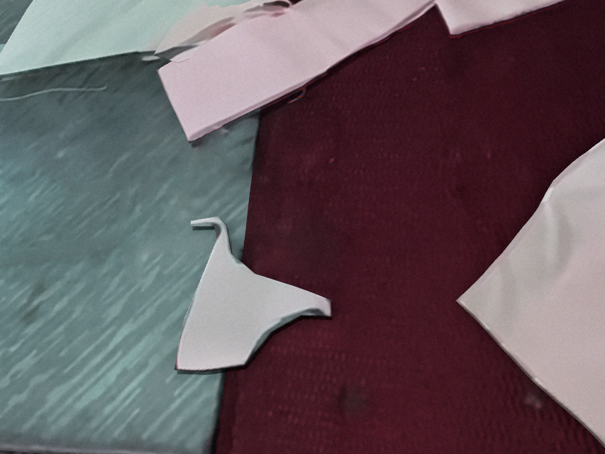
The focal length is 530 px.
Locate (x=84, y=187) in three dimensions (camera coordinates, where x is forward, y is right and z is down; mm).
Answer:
(340, -139, -25)

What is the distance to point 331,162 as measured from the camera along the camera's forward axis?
0.297 m

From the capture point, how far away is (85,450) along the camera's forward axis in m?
0.261

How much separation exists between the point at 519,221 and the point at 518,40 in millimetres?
114

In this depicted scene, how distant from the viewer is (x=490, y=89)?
0.954 feet

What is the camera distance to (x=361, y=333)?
250 mm

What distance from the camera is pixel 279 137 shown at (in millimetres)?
315

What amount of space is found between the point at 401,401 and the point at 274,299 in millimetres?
77

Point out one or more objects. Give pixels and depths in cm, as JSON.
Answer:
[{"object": "white curved fabric scrap", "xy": [239, 328], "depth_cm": 26.5}]

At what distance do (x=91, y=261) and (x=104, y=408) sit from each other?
0.087m

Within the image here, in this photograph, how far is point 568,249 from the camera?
9.27 inches

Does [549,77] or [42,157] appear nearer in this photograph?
[549,77]

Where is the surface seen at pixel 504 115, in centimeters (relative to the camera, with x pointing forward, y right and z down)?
(28.1, 10.6, -5.8)

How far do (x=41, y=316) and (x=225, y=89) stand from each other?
17.2cm

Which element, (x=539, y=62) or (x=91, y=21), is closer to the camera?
(x=539, y=62)

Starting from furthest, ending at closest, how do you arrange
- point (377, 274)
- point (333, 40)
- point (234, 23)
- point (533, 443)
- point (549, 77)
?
point (234, 23) > point (333, 40) > point (549, 77) > point (377, 274) > point (533, 443)

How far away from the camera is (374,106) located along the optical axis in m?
0.307

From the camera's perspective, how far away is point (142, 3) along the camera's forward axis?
1.275 ft
